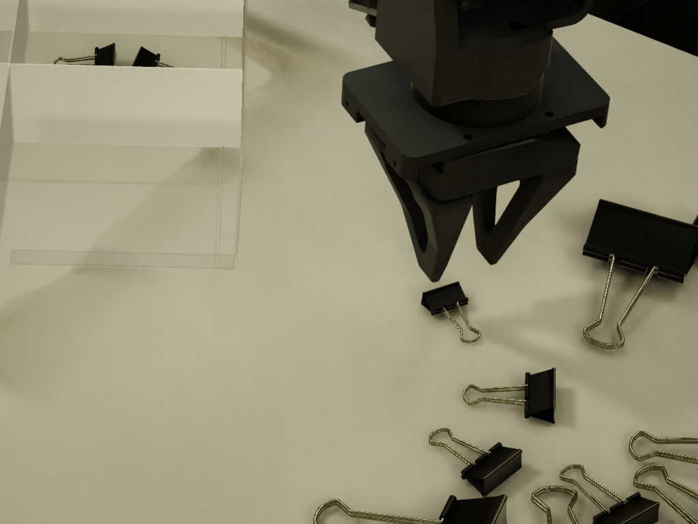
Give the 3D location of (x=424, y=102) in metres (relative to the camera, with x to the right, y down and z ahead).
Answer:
(0.032, -0.068, 0.996)

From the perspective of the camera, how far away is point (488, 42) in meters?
0.955

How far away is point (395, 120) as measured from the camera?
992 mm

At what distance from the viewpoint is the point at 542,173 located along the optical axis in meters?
1.015

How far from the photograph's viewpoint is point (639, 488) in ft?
3.334

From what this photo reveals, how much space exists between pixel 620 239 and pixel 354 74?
0.180 meters

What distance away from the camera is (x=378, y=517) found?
0.992 meters

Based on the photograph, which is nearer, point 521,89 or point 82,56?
point 521,89

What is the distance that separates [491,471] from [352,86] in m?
0.177

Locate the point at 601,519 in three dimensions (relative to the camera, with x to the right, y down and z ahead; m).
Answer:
(0.108, 0.110, 0.996)

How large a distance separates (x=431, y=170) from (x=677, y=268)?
0.574 ft

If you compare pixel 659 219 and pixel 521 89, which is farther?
pixel 659 219

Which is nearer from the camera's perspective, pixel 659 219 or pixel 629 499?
pixel 629 499

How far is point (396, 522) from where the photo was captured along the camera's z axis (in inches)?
38.95

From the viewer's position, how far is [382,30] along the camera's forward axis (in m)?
0.992

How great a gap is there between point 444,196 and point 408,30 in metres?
0.075

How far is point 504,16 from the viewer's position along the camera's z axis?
0.967 metres
